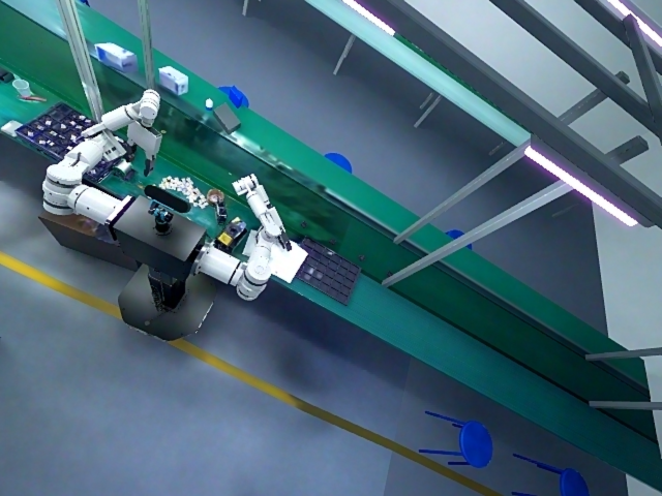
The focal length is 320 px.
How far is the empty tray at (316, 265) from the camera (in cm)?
213.7
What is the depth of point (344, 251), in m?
2.238
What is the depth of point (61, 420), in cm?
189.8
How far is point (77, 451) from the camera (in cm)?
187.3
